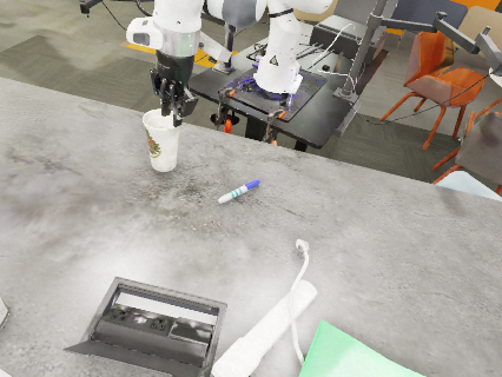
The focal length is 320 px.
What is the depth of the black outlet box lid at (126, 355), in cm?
49.2
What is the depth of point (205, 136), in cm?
100.2
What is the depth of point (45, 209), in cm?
71.4
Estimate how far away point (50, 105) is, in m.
0.988
